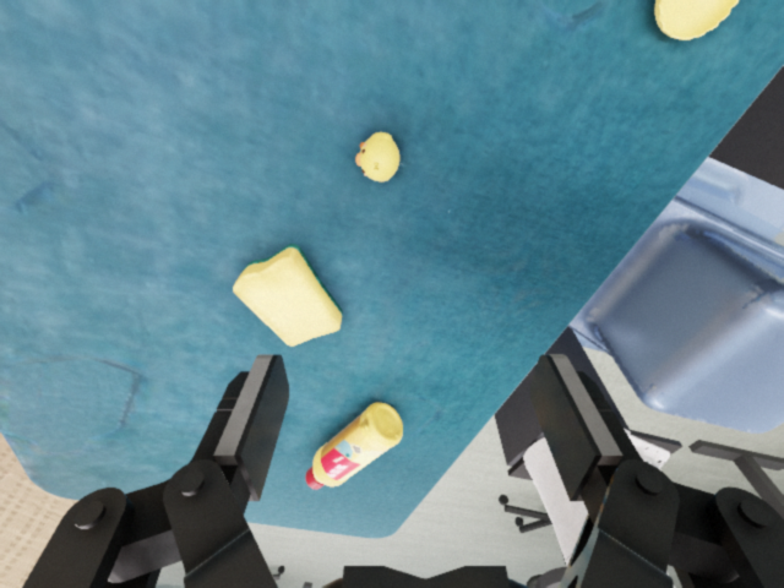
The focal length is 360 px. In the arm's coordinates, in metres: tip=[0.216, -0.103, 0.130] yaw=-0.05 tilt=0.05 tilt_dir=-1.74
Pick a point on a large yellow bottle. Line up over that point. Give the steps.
Large yellow bottle: pixel (349, 456)
Where the gripper would land: (401, 163)
Error right in the image ~ -0.062 m
Error up in the image ~ -0.368 m
Image right, in the arm's axes = (cos(yaw), sin(yaw)) = (cos(-0.05), sin(-0.05)) = (0.999, -0.050)
Image up, in the arm's axes = (-sin(yaw), cos(yaw)) = (0.050, 0.999)
Move = error right * image right + error up * image up = -0.062 * (0.999, -0.050) + (-0.368) * (0.050, 0.999) = (-0.080, -0.365) m
New position = tip + move = (0.216, -0.103) + (-0.080, -0.365) = (0.136, -0.468) m
Distance to move = sqrt((-0.080)**2 + (-0.365)**2) = 0.374 m
Lined up before the move (within 0.02 m)? 0.374 >= 0.02, so no
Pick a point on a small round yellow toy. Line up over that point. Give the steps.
Small round yellow toy: pixel (375, 157)
Where the gripper would land: (401, 163)
Error right in the image ~ -0.020 m
Error up in the image ~ 0.014 m
Image right, in the arm's axes = (cos(yaw), sin(yaw)) = (cos(-0.05), sin(-0.05)) = (0.999, -0.050)
Image up, in the arm's axes = (-sin(yaw), cos(yaw)) = (0.050, 0.999)
Move = error right * image right + error up * image up = -0.020 * (0.999, -0.050) + 0.014 * (0.050, 0.999) = (-0.019, 0.015) m
New position = tip + move = (0.216, -0.103) + (-0.019, 0.015) = (0.197, -0.088) m
Distance to move = sqrt((-0.019)**2 + 0.015**2) = 0.024 m
Lined up before the move (within 0.02 m)? 0.024 >= 0.02, so no
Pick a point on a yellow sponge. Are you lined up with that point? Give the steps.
Yellow sponge: pixel (299, 311)
Where the gripper would land: (401, 163)
Error right in the image ~ -0.101 m
Error up in the image ~ -0.141 m
Image right, in the arm's axes = (cos(yaw), sin(yaw)) = (cos(-0.05), sin(-0.05)) = (0.999, -0.050)
Image up, in the arm's axes = (-sin(yaw), cos(yaw)) = (0.050, 0.999)
Move = error right * image right + error up * image up = -0.101 * (0.999, -0.050) + (-0.141) * (0.050, 0.999) = (-0.108, -0.136) m
New position = tip + move = (0.216, -0.103) + (-0.108, -0.136) = (0.108, -0.239) m
Distance to move = sqrt((-0.108)**2 + (-0.136)**2) = 0.174 m
Lined up (within 0.02 m)? 0.174 >= 0.02, so no
